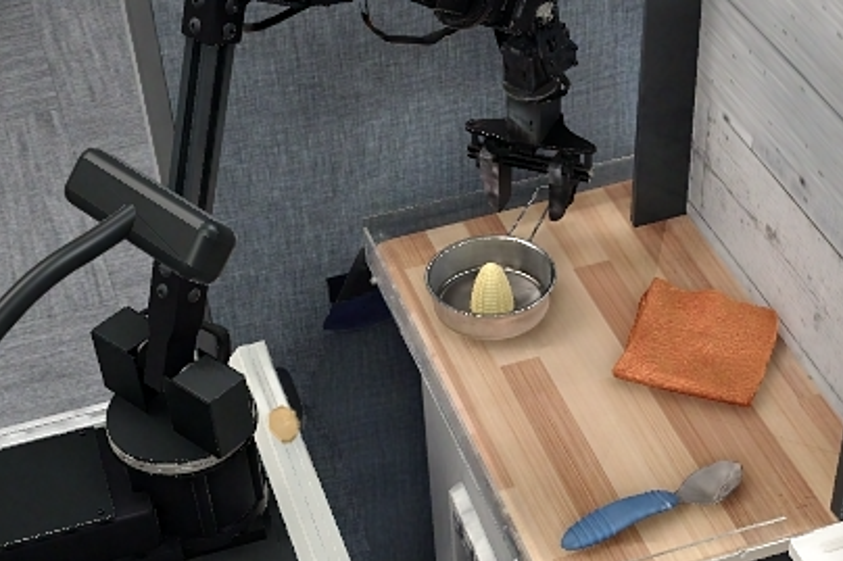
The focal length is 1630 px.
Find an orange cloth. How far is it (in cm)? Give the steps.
Location: (666, 343)
Edges: (632, 325), (769, 359)
Apparent size = sqrt((769 - 632)^2 + (359 - 325)^2) = 141 px
Actual size ≈ 9.9 cm
Depth = focal length * actual size / apparent size = 1630 * 9.9 / 141 = 114.4 cm
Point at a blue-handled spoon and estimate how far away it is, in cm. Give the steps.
Location: (702, 480)
Edges: (561, 542), (742, 472)
Apparent size = sqrt((742 - 561)^2 + (542 - 472)^2) = 194 px
Actual size ≈ 13.1 cm
Depth = focal length * actual size / apparent size = 1630 * 13.1 / 194 = 110.1 cm
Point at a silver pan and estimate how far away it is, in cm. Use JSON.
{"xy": [466, 263], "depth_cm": 123.3}
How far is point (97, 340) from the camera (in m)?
1.005
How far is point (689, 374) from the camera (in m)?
1.128
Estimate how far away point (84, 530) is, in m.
1.001
